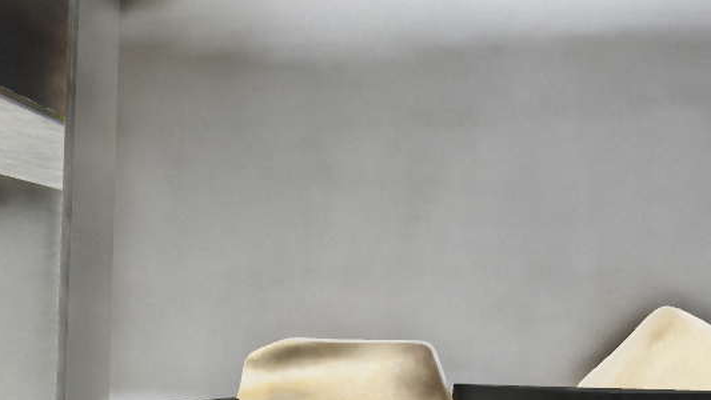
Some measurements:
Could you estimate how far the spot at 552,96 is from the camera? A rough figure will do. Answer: 7 inches
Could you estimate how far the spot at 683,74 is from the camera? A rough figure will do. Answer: 7 inches
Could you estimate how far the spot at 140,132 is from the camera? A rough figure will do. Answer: 7 inches
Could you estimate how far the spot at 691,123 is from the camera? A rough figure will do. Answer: 7 inches
